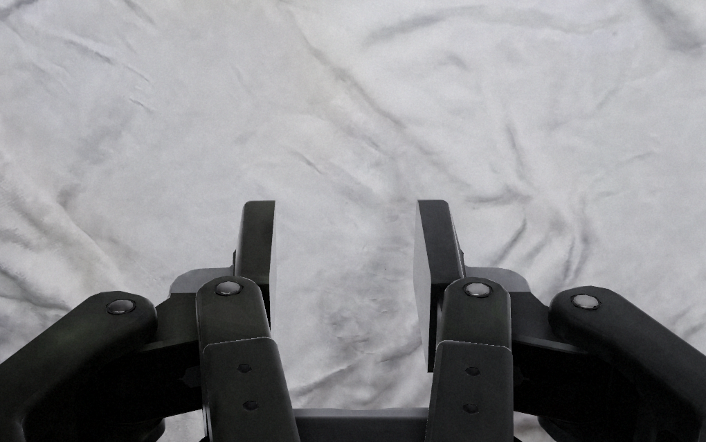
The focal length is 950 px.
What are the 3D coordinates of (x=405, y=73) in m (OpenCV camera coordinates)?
(0.019, -0.052, 0.338)

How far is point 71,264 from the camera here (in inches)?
15.84

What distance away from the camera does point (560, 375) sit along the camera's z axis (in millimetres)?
165

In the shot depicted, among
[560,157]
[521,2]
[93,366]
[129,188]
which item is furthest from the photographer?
[129,188]

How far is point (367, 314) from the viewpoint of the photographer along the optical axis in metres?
0.385

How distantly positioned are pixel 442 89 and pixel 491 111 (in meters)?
0.019

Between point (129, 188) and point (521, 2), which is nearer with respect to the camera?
point (521, 2)

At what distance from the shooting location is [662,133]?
32.5 cm

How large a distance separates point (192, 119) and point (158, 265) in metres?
0.068

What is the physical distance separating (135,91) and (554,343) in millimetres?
245

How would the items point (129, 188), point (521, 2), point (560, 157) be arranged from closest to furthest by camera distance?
point (521, 2) < point (560, 157) < point (129, 188)

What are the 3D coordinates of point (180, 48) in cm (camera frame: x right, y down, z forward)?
(-6.5, -6.5, 35.5)

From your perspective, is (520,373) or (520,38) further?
(520,38)

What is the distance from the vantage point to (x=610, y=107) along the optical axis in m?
0.326

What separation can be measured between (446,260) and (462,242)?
17.9cm

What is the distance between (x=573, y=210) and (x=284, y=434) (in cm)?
23.6

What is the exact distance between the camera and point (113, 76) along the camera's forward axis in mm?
364

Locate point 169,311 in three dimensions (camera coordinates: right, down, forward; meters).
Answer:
(-0.033, 0.016, 0.171)

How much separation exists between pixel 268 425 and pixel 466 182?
0.231 m

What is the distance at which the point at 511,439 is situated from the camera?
12.9 cm

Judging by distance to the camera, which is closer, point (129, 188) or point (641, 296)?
point (641, 296)

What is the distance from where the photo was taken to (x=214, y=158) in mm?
371

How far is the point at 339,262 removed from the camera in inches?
14.78
